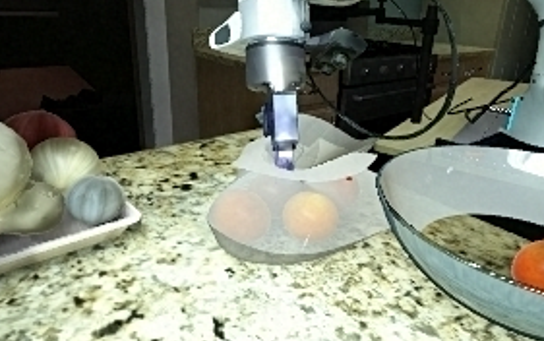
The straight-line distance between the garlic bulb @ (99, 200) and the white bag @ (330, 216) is 242 millimetres.
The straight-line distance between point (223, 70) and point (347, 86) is 590 millimetres.
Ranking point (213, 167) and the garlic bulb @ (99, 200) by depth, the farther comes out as point (213, 167).
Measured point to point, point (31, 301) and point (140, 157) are 344 millimetres apart.
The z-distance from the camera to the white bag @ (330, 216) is 434 millimetres.
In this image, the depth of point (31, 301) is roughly 378 millimetres.
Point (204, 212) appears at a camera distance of 529 millimetres.
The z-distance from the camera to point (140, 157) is 694 millimetres.
